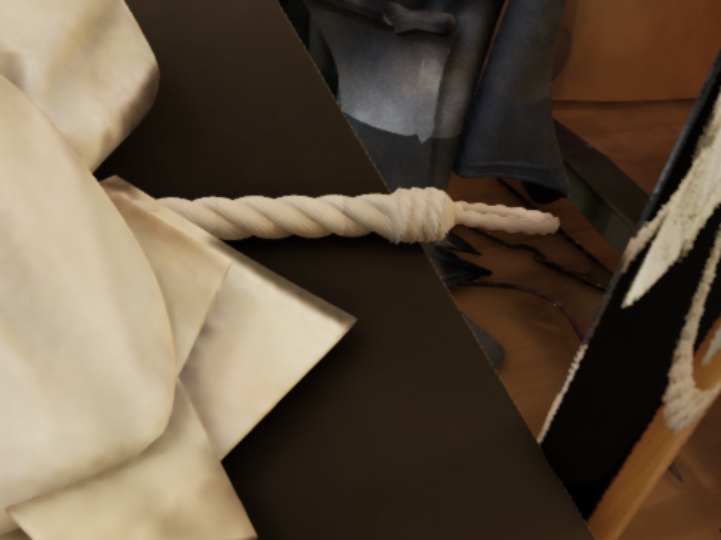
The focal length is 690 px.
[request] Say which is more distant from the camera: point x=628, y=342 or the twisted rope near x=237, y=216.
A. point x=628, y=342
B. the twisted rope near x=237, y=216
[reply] B. the twisted rope near x=237, y=216
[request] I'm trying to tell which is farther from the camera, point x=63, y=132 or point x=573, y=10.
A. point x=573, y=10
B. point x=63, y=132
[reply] A. point x=573, y=10
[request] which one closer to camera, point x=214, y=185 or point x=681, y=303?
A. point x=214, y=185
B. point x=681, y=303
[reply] B. point x=681, y=303
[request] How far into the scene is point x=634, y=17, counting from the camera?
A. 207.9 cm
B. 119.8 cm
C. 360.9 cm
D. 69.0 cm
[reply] B. 119.8 cm
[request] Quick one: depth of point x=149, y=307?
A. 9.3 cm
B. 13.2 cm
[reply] B. 13.2 cm
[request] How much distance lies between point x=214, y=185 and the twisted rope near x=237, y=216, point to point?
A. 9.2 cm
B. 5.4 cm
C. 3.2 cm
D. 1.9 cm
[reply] C. 3.2 cm
